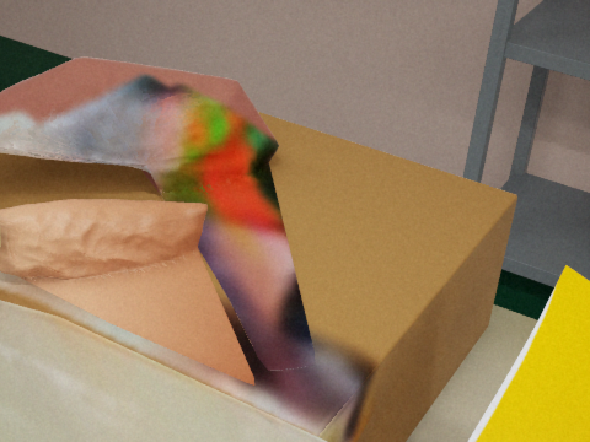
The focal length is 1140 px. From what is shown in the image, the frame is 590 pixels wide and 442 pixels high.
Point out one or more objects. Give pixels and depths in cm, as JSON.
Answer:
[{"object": "package", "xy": [166, 295], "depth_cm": 100.5}]

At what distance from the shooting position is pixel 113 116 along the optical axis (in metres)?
1.12

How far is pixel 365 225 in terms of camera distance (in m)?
1.15

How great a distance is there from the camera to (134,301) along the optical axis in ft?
3.25

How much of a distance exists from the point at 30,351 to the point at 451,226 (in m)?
0.47

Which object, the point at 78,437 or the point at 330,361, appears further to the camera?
the point at 330,361

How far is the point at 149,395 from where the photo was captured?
867mm

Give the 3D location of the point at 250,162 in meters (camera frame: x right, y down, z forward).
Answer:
(-0.048, -0.062, 1.208)

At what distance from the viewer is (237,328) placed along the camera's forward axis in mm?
976

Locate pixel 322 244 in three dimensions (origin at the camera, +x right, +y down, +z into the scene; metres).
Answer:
(0.027, 0.023, 1.110)

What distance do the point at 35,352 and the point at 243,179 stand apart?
0.38 meters

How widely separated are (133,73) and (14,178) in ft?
0.54

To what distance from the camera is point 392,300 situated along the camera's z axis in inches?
40.90

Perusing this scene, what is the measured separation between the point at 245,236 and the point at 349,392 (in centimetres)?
24.4

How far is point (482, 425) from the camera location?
34.05 inches

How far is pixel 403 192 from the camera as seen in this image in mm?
1222

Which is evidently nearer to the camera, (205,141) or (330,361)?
(330,361)

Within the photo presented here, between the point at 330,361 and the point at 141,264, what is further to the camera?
the point at 141,264
